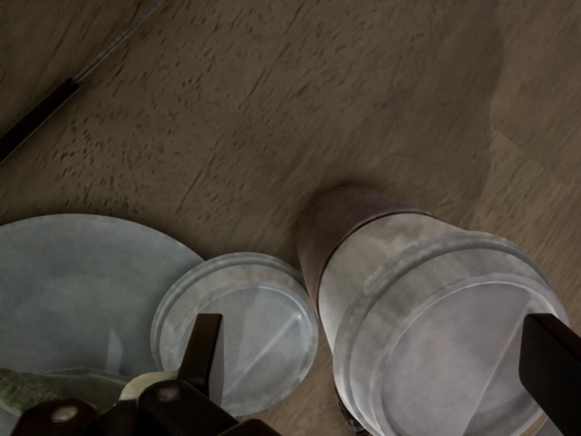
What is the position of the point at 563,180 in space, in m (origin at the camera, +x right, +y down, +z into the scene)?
(0.165, -0.023, 0.330)

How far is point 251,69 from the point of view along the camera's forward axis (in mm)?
267

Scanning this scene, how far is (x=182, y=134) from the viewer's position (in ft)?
0.88

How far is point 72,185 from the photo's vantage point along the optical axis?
0.26 metres

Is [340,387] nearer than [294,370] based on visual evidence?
Yes

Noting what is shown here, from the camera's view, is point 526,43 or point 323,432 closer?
point 526,43

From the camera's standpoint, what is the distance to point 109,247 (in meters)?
0.27

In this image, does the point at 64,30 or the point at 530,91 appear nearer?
the point at 64,30

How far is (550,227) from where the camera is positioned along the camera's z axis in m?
0.34

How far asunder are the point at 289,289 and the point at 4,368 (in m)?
0.13

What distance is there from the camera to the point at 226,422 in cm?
9.9

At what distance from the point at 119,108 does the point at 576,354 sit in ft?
0.70

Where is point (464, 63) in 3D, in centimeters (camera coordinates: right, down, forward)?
(9.3, -8.2, 29.2)

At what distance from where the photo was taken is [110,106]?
257mm

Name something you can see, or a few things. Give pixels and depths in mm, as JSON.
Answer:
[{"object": "black handled utensil", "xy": [16, 132], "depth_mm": 231}]

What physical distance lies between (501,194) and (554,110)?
0.06m

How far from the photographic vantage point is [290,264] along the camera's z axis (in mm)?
305

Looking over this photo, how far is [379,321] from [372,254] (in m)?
0.03
